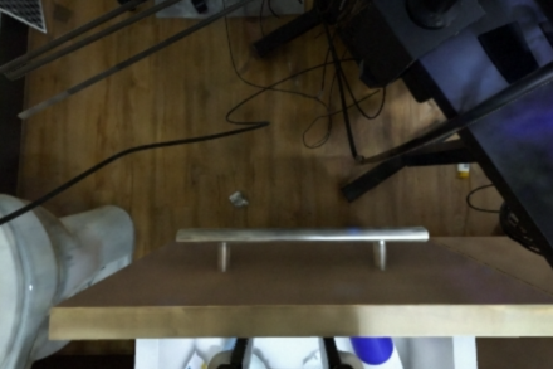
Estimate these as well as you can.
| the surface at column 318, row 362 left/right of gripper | right |
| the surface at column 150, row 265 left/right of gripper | left |
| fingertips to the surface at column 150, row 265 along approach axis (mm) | 26 |
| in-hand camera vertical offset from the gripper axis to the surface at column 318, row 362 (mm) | down by 76 |
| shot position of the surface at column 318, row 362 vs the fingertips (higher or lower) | lower |
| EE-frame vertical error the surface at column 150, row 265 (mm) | up by 28 |
